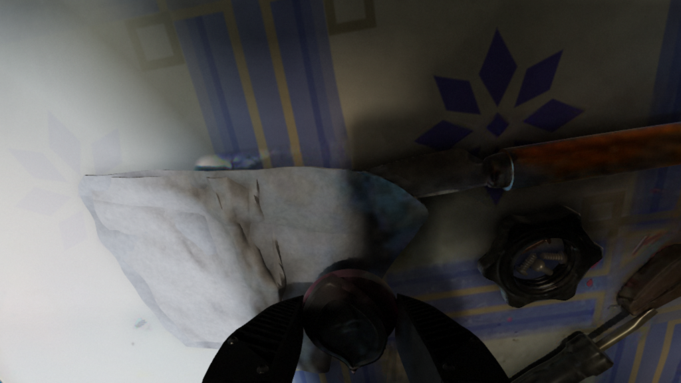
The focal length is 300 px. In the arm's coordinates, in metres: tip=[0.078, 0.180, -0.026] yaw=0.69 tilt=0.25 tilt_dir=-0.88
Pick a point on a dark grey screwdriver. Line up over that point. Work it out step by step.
Dark grey screwdriver: pixel (576, 368)
Where the gripper would land: (348, 284)
Error right in the image ≈ 0.155 m
Error up in the image ≈ -0.065 m
Image right, in the arm's axes = (cos(yaw), sin(yaw)) = (cos(0.69), sin(0.69)) = (0.771, 0.637)
Image up, in the arm's axes = (-sin(yaw), cos(yaw)) = (-0.637, 0.771)
Move = error right · image right + error up · image up = 0.155 · (0.771, 0.637) + (-0.065) · (-0.637, 0.771) = (0.161, 0.049) m
Target = tip + move = (0.078, 0.180) + (0.161, 0.049) = (0.239, 0.229) m
Length of the move = √(0.161² + 0.049²) = 0.168 m
Lined up before the move (within 0.02 m)? 0.168 ≥ 0.02, so no
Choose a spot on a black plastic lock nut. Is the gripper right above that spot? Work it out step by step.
Black plastic lock nut: pixel (579, 252)
Where the gripper would land: (348, 284)
Error right in the image ≈ 0.137 m
Error up in the image ≈ 0.023 m
Image right, in the arm's axes = (cos(yaw), sin(yaw)) = (cos(0.69), sin(0.69)) = (0.771, 0.637)
Image up, in the arm's axes = (-sin(yaw), cos(yaw)) = (-0.637, 0.771)
Move = error right · image right + error up · image up = 0.137 · (0.771, 0.637) + 0.023 · (-0.637, 0.771) = (0.091, 0.105) m
Target = tip + move = (0.078, 0.180) + (0.091, 0.105) = (0.169, 0.285) m
Length of the move = √(0.091² + 0.105²) = 0.139 m
Lined up (within 0.02 m)? 0.139 ≥ 0.02, so no
